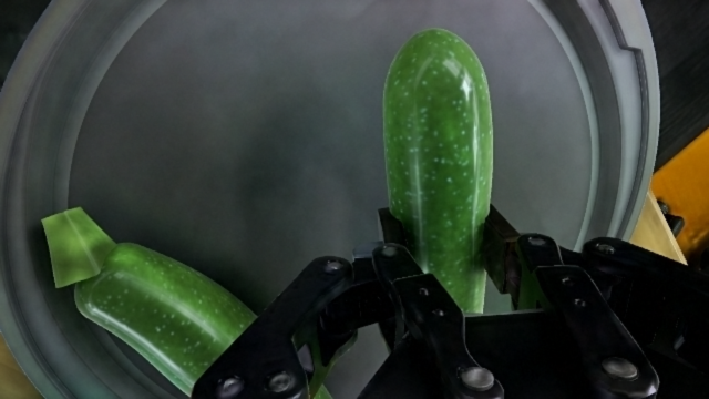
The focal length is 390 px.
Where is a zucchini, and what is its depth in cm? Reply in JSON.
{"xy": [428, 102], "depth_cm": 12.9}
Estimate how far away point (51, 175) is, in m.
0.167
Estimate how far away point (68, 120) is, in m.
0.162
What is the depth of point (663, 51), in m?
1.099
